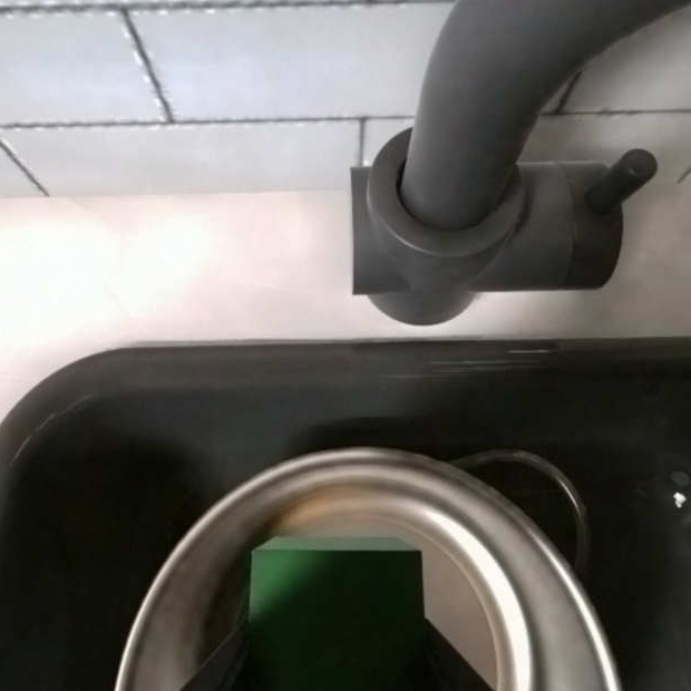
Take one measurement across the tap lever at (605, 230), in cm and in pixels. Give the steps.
Actual span ≈ 2.8 cm
Endpoints: (605, 166), (606, 284)
Apparent span = √((606 - 605)² + (284 - 166)²) = 118 px
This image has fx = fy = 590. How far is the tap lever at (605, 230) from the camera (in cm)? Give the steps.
Distance = focal length · actual span / apparent span = 590 · 2.8 / 118 = 14.0 cm
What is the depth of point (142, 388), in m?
0.159
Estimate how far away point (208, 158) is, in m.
0.167
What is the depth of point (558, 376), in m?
0.156
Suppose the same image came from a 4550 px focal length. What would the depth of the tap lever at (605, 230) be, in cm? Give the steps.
Distance = focal length · actual span / apparent span = 4550 · 2.8 / 118 = 108.0 cm
